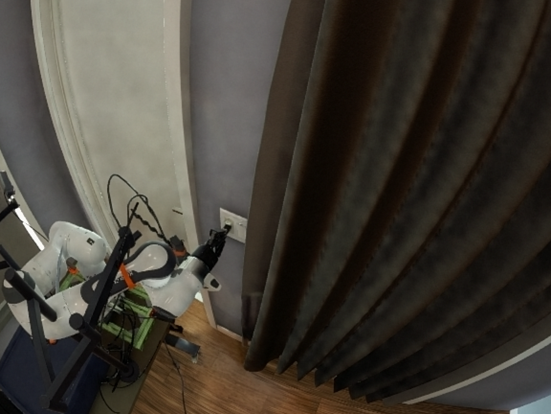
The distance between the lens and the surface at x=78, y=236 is 77.5cm.
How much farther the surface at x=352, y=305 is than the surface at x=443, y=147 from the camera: 38.8cm.
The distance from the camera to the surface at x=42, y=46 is 78.0cm.
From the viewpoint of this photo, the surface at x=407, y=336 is 82.5cm away.
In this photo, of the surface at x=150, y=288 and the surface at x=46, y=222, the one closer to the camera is the surface at x=150, y=288.
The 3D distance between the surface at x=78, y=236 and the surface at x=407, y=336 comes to 114.3cm.
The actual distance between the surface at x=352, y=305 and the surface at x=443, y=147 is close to 56.4cm.
